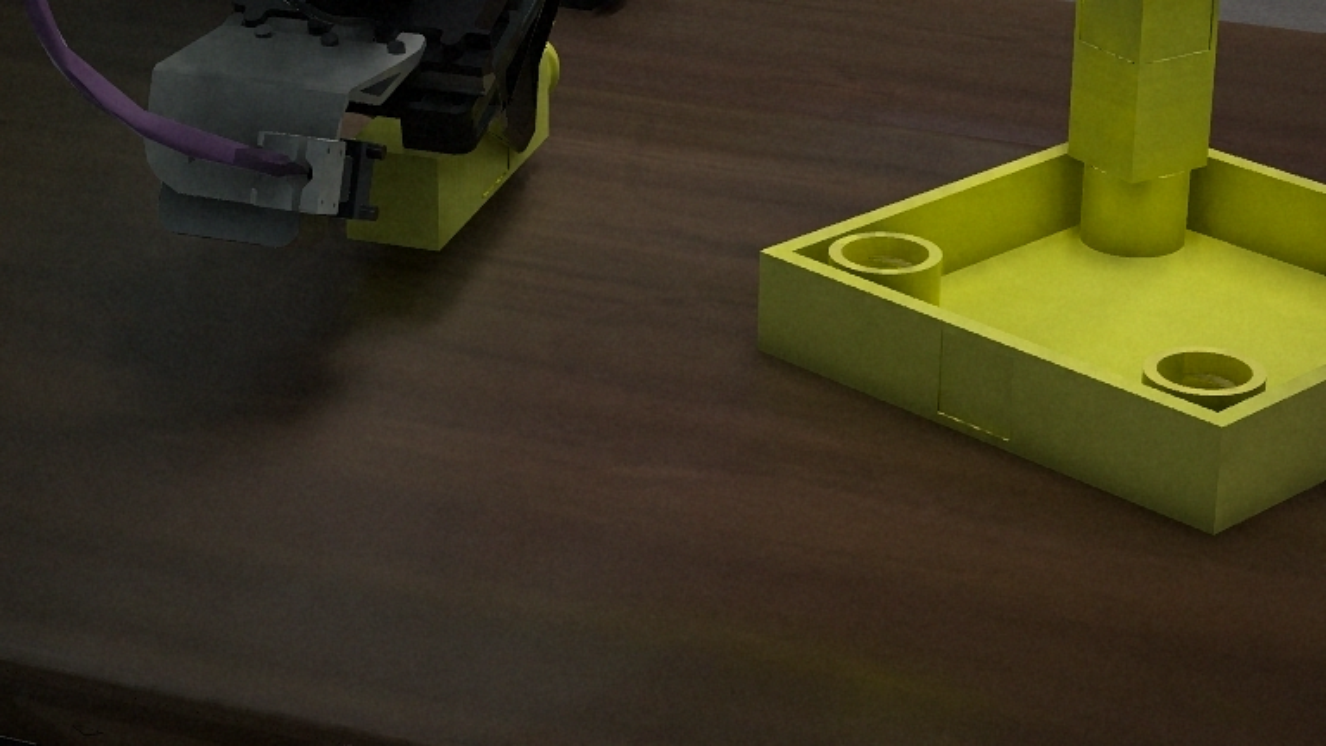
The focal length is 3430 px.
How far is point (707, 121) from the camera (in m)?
1.16
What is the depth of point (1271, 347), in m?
0.97
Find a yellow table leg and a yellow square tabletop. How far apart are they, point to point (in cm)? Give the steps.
Yellow table leg: pixel (1138, 111), depth ≈ 100.9 cm
Yellow square tabletop: pixel (1005, 306), depth ≈ 99.5 cm
Gap across the image ≈ 7.0 cm
Depth gap = 100.9 − 99.5 = 1.4 cm
Distance = √(gap across the image² + depth gap²) = √(7.0² + 1.4²) = 7.1 cm
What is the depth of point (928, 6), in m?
1.28
